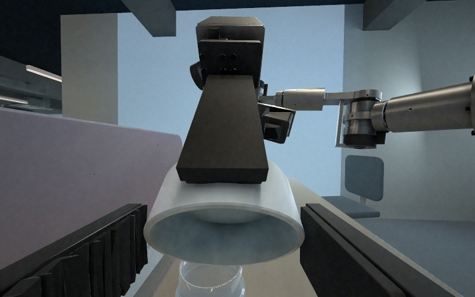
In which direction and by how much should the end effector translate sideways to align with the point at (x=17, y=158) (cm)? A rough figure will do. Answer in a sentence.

For the fingers to line up with the point at (x=17, y=158), the hand should shift 16 centimetres left.

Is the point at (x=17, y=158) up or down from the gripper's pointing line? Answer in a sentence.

For pointing at the point at (x=17, y=158), the required vertical shift in the gripper's own frame is up.

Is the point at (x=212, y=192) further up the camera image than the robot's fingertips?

Yes.

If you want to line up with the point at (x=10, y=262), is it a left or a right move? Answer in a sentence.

Compared with the jaws, the point at (x=10, y=262) is off to the left.

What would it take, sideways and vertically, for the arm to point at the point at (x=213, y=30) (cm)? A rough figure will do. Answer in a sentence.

The end effector points straight at the point at (x=213, y=30) after shifting 1 centimetre left and 11 centimetres up.

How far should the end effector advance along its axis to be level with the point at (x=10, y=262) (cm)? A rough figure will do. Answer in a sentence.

Measured along the approach axis, the fingertips are short of the point at (x=10, y=262) by 4 centimetres.

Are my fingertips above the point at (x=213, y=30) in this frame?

No.

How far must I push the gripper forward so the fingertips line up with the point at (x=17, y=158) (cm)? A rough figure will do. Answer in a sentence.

The point at (x=17, y=158) lies ahead of the gripper tips, along the gripper axis, by 5 centimetres.

